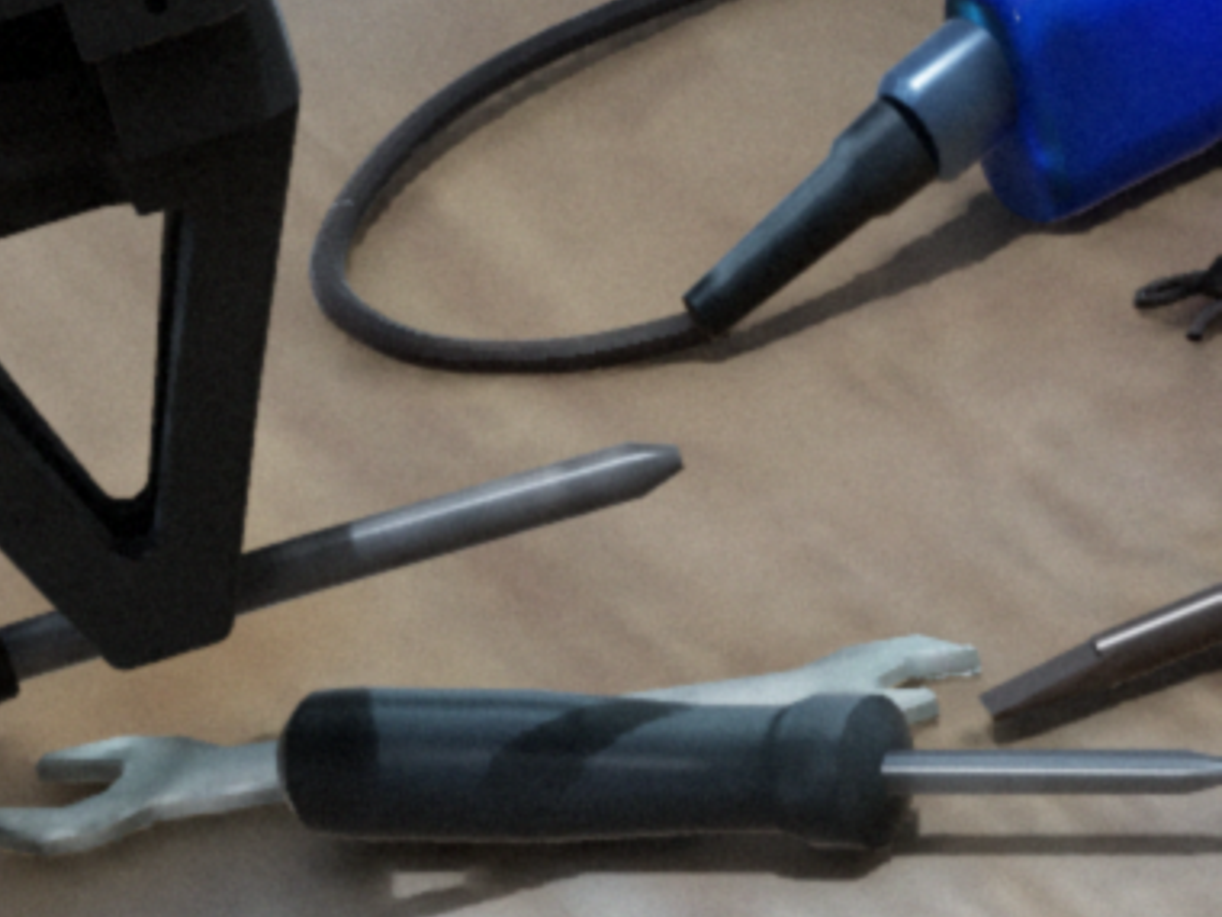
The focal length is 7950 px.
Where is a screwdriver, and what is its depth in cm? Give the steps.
Position in the image: (490, 748)
Edge pixels: (748, 832), (750, 704)
Apparent span = √((750 - 748)² + (832 - 704)²) = 128 px
Actual span ≈ 1.5 cm
Distance = focal length · actual span / apparent span = 7950 · 1.5 / 128 = 93.2 cm
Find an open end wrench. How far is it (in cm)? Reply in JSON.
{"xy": [181, 780], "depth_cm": 98.1}
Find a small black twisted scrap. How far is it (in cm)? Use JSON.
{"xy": [1165, 294], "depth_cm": 103.6}
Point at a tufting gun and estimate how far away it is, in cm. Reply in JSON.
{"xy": [1107, 88], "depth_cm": 106.7}
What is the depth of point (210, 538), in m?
0.91
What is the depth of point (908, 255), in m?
1.08
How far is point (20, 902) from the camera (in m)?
0.97
